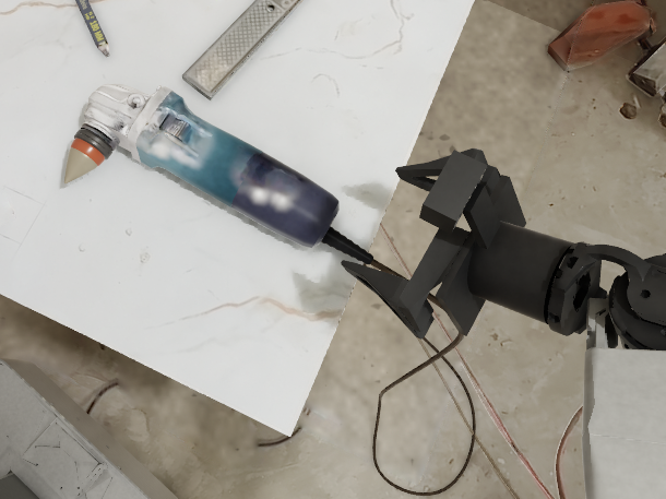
Range to the spot at column 123, row 91?
A) 59.6 cm
B) 41.3 cm
Answer:
A
Please tell me the depth of the spot at column 76, row 311 as seen from the camera.
A) 114.0 cm
B) 61.2 cm
C) 212.3 cm
Answer:
B
How far back from the lens is the reddish-brown block @ column 595, row 37?
A) 285.3 cm
B) 482.6 cm
C) 168.6 cm
Answer:
C
How far does the black cord @ column 459, row 336 sit from the spot at column 123, row 91?
A) 25.9 cm
B) 70.0 cm
C) 42.6 cm
Answer:
C
please estimate depth for the spot at column 240, row 333
A) 140.7 cm
B) 63.1 cm
C) 94.2 cm
D) 210.2 cm
Answer:
B
What depth does the camera see the black cord @ column 459, row 336 at?
A) 71.4 cm
B) 122.8 cm
Answer:
A
